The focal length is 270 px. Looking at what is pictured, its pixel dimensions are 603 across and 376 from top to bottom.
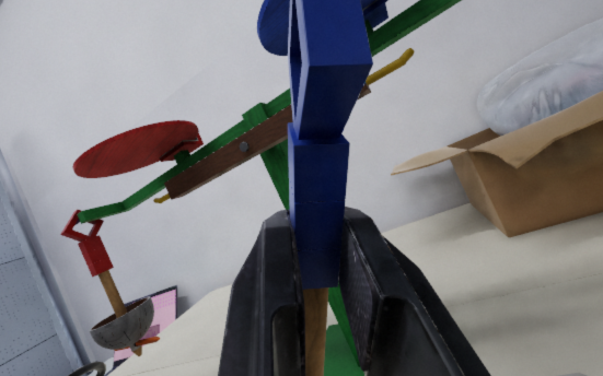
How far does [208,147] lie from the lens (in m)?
0.314

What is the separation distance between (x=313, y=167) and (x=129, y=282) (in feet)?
4.597

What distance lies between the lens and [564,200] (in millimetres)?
412

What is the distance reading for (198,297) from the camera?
104.6 centimetres

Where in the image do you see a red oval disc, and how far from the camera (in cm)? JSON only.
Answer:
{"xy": [123, 155], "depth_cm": 27.2}

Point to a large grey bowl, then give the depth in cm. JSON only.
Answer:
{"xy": [135, 327], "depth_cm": 33.9}

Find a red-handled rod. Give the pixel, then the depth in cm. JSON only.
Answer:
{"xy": [94, 245], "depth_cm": 35.7}

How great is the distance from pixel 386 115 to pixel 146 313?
67.2cm

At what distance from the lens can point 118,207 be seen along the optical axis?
38.5cm

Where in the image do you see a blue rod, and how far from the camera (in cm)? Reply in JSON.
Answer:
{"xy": [335, 74], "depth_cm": 4.7}

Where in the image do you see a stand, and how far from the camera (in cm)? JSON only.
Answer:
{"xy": [192, 172], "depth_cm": 26.9}

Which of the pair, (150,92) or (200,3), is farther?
(150,92)

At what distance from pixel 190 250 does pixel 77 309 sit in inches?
34.24

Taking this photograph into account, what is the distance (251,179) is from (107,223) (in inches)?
29.92

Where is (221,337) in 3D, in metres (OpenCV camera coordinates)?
(-0.164, 0.301, 0.549)

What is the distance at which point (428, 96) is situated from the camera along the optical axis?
2.260ft

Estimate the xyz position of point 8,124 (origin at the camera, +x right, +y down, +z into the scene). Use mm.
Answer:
(-1490, -327, 1288)

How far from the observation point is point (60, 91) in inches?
44.22

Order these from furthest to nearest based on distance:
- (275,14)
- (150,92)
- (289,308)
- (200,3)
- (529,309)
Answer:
(150,92), (200,3), (529,309), (275,14), (289,308)

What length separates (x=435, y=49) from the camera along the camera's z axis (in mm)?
668

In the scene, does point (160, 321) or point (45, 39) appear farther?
point (45, 39)

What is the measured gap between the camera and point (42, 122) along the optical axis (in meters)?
1.198
